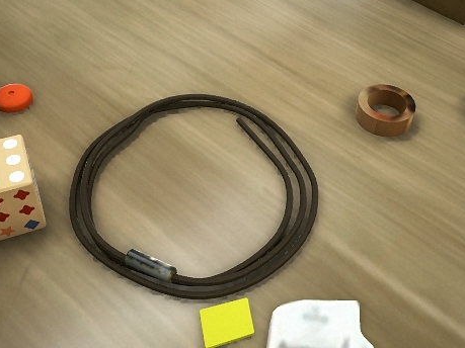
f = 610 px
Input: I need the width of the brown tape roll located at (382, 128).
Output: 55 mm
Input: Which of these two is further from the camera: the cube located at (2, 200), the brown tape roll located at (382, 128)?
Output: The brown tape roll
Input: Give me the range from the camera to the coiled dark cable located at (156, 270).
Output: 451 mm
